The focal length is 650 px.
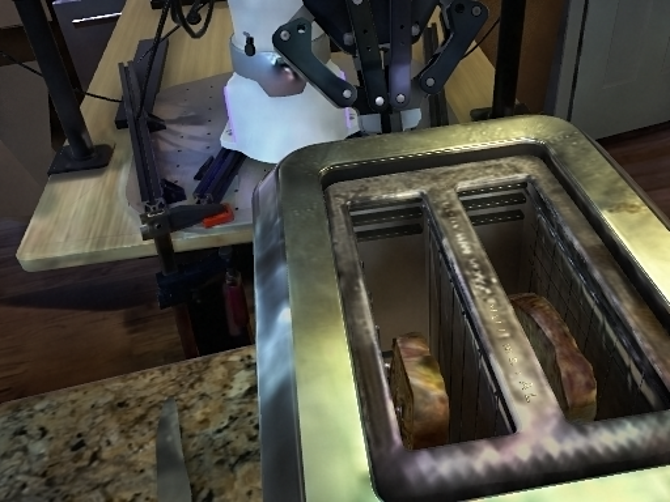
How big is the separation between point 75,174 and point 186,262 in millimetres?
219

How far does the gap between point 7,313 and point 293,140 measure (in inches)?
60.43

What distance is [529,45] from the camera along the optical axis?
2.148 meters

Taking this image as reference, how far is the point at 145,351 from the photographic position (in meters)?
1.786

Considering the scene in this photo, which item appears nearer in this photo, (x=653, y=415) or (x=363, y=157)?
(x=653, y=415)

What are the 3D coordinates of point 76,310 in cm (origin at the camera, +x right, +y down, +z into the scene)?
(-77.5, 17.9, 194.1)

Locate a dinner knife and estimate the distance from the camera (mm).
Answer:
[176,490], 410 mm

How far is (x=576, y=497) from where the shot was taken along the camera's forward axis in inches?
7.03

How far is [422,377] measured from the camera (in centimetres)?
25.3

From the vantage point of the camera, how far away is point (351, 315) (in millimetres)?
258

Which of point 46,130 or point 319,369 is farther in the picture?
point 46,130

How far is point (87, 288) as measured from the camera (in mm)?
2019

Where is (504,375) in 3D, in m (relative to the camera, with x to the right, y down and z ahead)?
(0.059, 0.044, 0.227)

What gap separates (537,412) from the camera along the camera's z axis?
0.702 feet

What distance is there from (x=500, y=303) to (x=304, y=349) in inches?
3.23

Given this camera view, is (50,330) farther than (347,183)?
Yes

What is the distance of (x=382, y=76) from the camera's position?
0.371 meters

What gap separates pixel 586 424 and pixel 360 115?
0.748 feet
